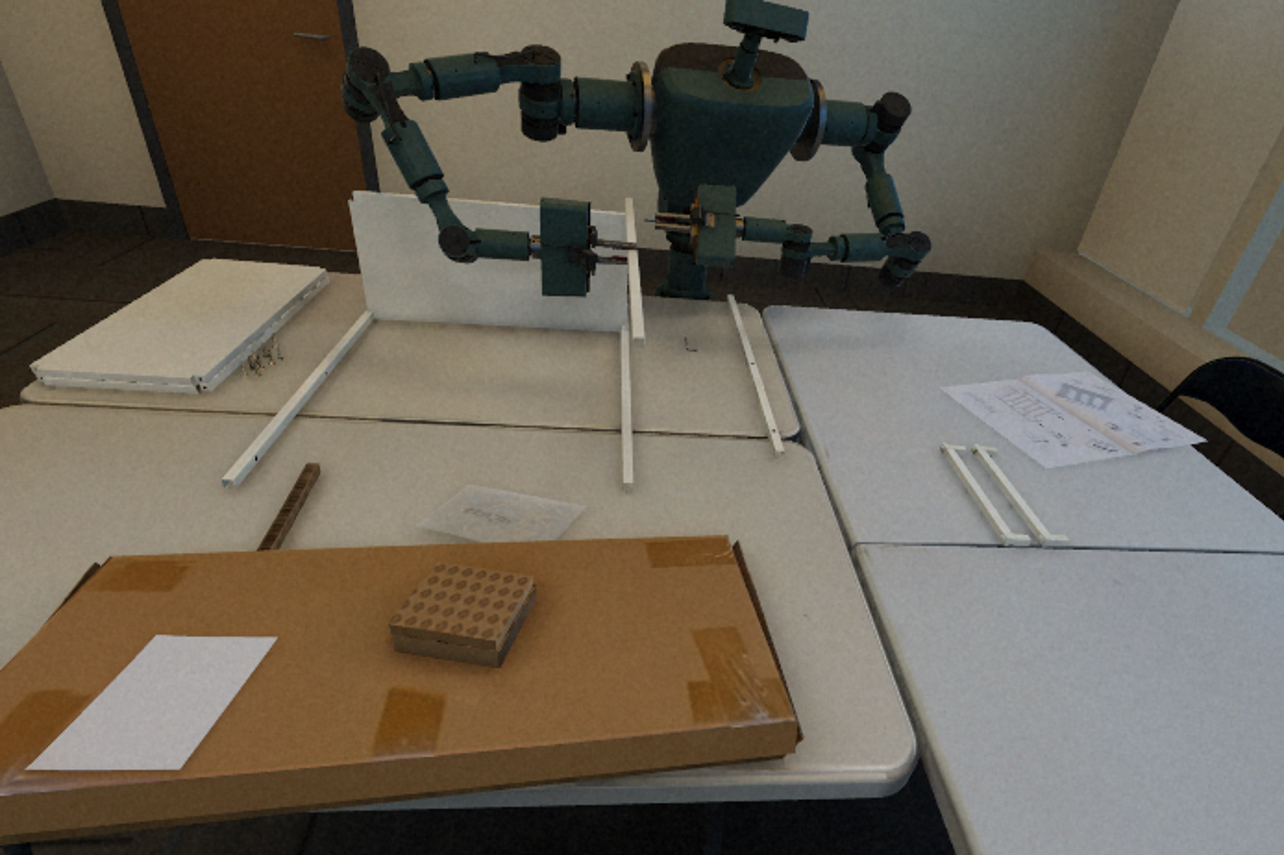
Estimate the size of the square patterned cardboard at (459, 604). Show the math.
True size: about 10.8 cm
Opposite edges: (409, 597), (517, 613)
Size in pixels = sqrt((517 - 409)^2 + (613 - 597)^2) = 109 px
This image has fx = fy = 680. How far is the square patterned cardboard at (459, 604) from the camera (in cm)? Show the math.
Depth = focal length * true size / size in pixels = 680 * 10.8 / 109 = 67.4 cm
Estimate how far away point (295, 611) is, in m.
0.689
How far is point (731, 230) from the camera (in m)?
1.327
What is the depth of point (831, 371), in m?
1.412
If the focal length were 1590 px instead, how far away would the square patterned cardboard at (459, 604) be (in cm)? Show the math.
Depth = focal length * true size / size in pixels = 1590 * 10.8 / 109 = 157.5 cm
